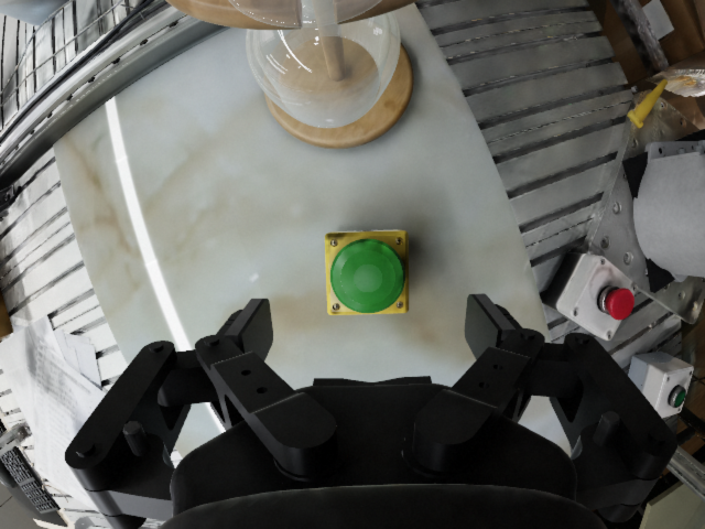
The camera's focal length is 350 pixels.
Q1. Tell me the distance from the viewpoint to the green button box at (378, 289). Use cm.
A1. The camera is separated from the green button box at (378, 289) by 27.2cm.

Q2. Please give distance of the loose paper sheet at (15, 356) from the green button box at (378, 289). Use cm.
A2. A straight line from the loose paper sheet at (15, 356) to the green button box at (378, 289) would be 62.2cm long.

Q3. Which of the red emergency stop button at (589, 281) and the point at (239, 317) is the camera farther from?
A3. Between the red emergency stop button at (589, 281) and the point at (239, 317), the object deeper in the scene is the red emergency stop button at (589, 281).

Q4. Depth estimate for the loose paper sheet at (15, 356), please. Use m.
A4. The distance from the camera to the loose paper sheet at (15, 356) is 0.391m.

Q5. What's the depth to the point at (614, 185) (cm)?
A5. Looking through the camera, the point at (614, 185) is about 32.5cm away.

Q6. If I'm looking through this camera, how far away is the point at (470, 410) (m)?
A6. From the viewpoint of this photo, the point at (470, 410) is 0.061m away.

